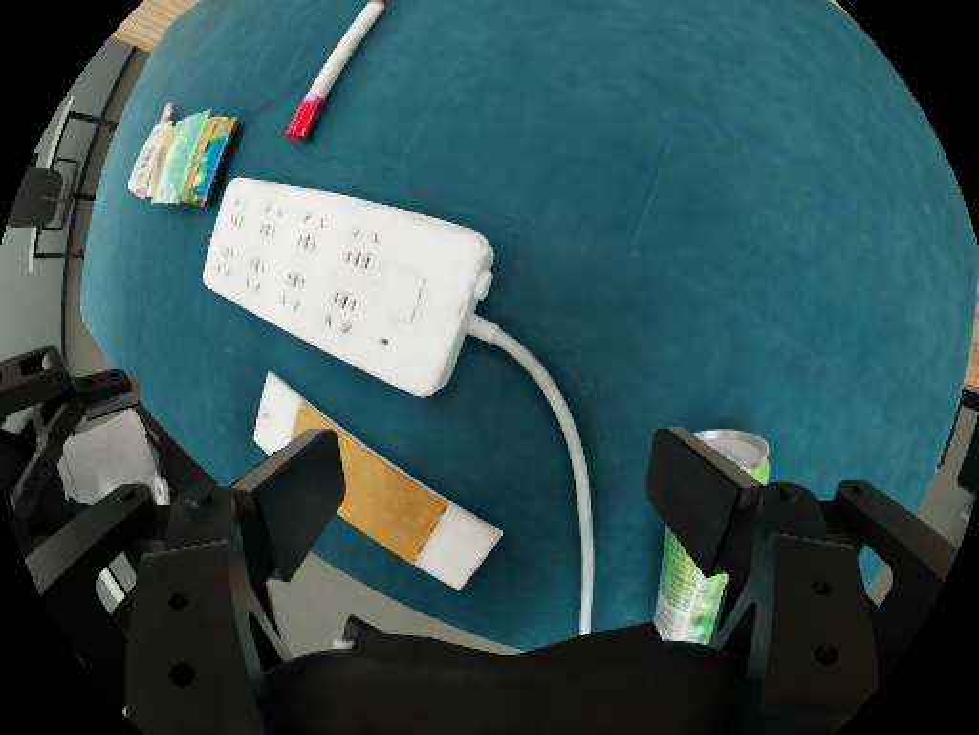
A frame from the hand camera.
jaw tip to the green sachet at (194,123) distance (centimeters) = 41.1
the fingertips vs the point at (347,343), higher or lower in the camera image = lower
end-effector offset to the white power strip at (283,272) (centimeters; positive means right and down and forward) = [-13.2, -6.6, +10.8]
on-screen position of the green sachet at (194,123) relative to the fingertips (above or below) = above
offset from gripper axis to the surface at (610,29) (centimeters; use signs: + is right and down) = [+8.0, -24.0]
